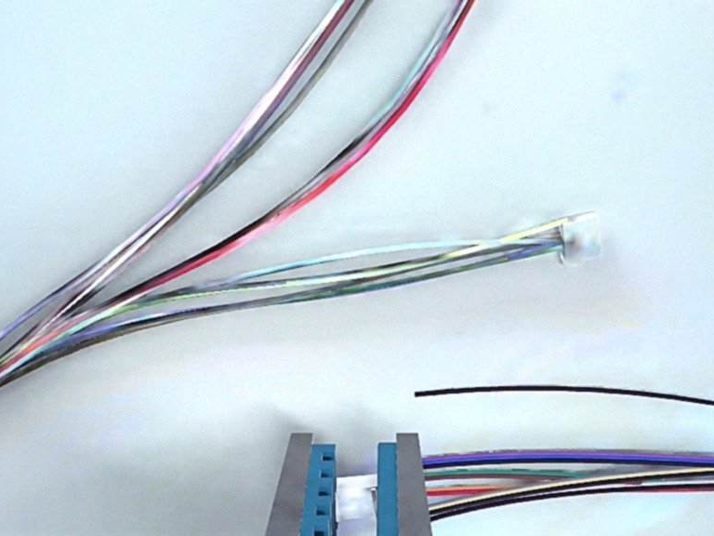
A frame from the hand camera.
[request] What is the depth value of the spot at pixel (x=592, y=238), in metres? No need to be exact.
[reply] 0.13 metres from the camera.
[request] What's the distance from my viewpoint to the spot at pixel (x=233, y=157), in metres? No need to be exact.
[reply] Looks like 0.12 metres.
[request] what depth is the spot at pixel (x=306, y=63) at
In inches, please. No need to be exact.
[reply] I'd estimate 4 inches.
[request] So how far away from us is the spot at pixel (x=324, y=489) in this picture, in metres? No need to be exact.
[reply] Estimated at 0.11 metres.
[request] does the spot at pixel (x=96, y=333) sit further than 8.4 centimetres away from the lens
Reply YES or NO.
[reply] YES
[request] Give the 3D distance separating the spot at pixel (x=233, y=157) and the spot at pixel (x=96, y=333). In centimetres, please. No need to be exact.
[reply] ~4 centimetres
